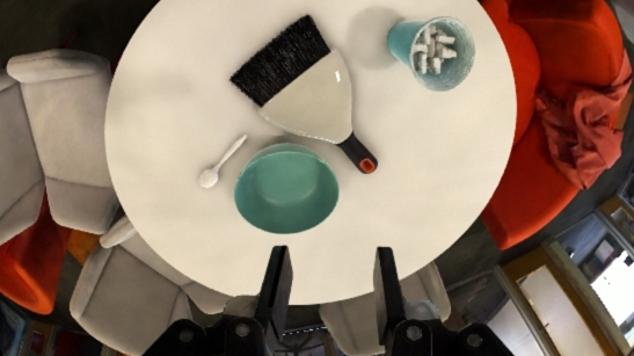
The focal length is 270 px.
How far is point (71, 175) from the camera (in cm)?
60.5
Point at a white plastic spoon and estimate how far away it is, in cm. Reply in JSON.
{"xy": [211, 179], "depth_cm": 42.3}
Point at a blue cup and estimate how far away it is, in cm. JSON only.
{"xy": [457, 66], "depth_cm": 31.8}
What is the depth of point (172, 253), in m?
0.52
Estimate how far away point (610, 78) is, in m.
0.52
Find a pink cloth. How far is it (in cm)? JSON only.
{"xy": [581, 149], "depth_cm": 71.2}
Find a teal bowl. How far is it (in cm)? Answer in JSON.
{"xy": [275, 193], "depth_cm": 48.2}
